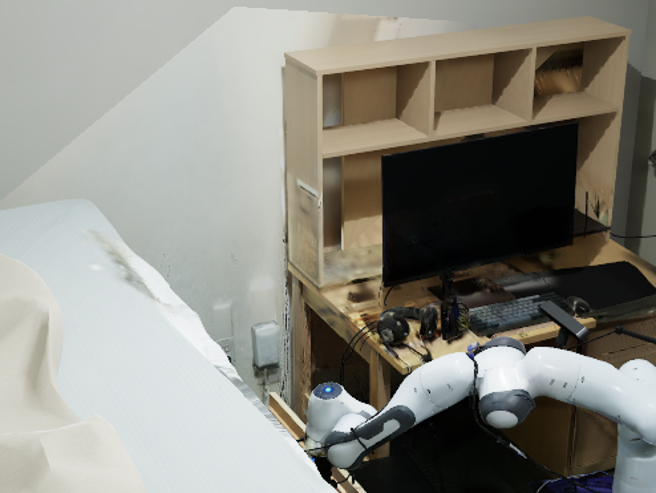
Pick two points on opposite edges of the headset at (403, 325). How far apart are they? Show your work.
Physical size ≈ 19.0 cm
Edge pixels: (382, 339), (433, 307)
Size in pixels = √((433 − 382)² + (339 − 307)²) = 60 px
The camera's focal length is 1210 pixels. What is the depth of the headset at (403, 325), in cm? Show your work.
Distance = focal length × physical size ÷ size in pixels = 1210 × 19.0 ÷ 60 = 383.2 cm
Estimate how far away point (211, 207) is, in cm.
411.1
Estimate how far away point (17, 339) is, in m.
2.667
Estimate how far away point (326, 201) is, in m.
4.319
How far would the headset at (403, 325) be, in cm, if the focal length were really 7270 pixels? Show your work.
Distance = focal length × physical size ÷ size in pixels = 7270 × 19.0 ÷ 60 = 2302.2 cm
